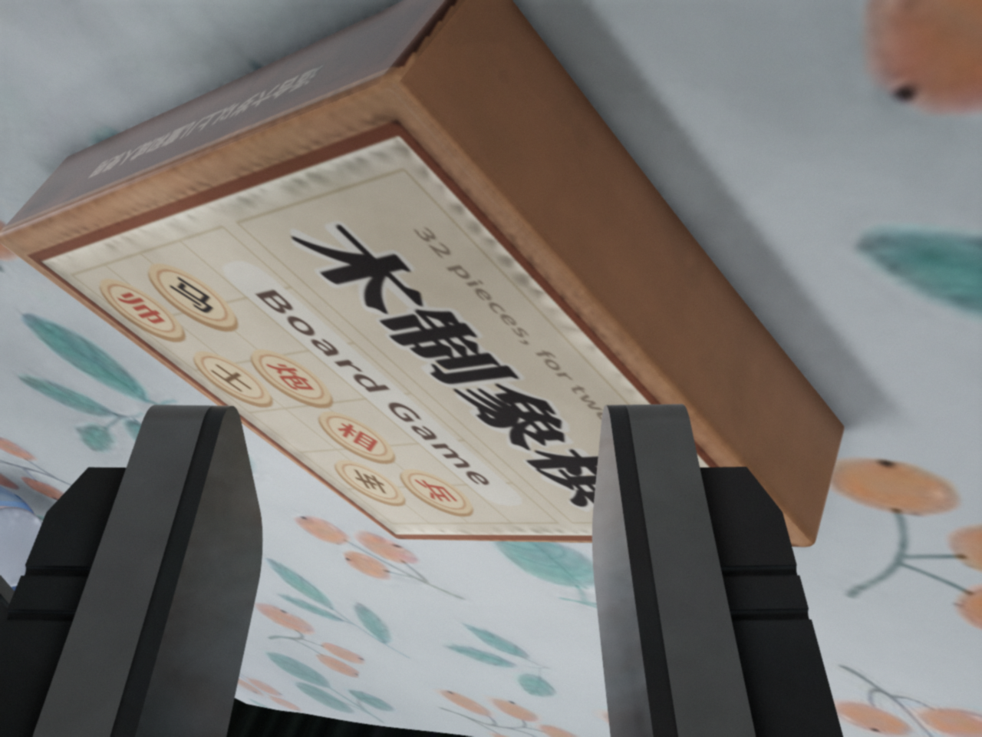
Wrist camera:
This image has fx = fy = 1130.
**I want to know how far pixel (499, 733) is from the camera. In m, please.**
0.517 m from the camera.

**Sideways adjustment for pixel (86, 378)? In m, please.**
For pixel (86, 378): 0.108 m to the left.

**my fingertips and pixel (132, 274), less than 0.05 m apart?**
no

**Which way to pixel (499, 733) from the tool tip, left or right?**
My answer: right.

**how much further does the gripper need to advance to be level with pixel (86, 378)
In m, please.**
Something like 0.168 m.

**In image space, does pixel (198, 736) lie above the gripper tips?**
No.

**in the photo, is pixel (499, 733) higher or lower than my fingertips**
In the photo, pixel (499, 733) appears lower than the fingertips.

